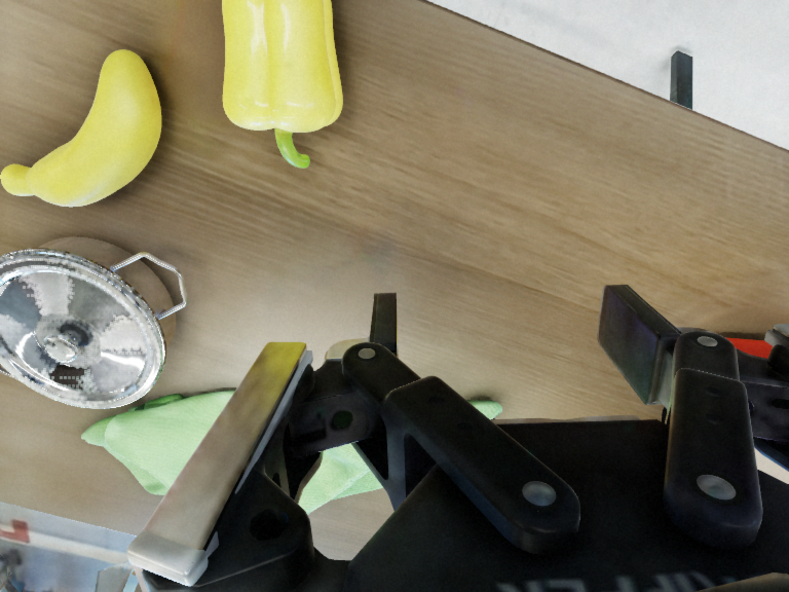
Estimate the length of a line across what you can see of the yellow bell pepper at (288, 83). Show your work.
Physical span: about 4.7 cm
Endpoints: (223, 84), (340, 83)
Apparent span = sqrt((340 - 223)^2 + (84 - 83)^2) = 117 px
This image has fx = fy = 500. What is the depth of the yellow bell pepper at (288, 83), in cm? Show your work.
Depth = focal length * physical span / apparent span = 500 * 4.7 / 117 = 20.1 cm
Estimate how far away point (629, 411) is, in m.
0.316
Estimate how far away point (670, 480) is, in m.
0.075
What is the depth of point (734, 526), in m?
0.068
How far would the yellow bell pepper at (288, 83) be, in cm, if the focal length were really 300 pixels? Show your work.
Depth = focal length * physical span / apparent span = 300 * 4.7 / 117 = 12.1 cm
